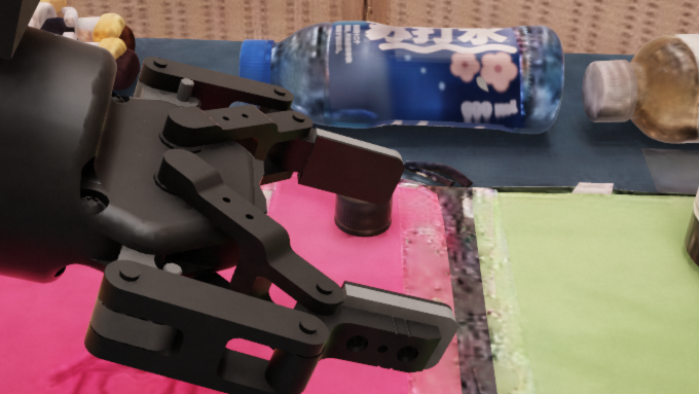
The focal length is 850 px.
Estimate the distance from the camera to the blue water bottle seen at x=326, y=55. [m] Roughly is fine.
0.53
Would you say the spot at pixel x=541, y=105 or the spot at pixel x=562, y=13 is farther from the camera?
spot at pixel x=562, y=13
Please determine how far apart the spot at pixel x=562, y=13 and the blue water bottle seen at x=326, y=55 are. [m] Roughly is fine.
0.63
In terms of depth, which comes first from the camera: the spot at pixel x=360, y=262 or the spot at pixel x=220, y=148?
spot at pixel x=220, y=148
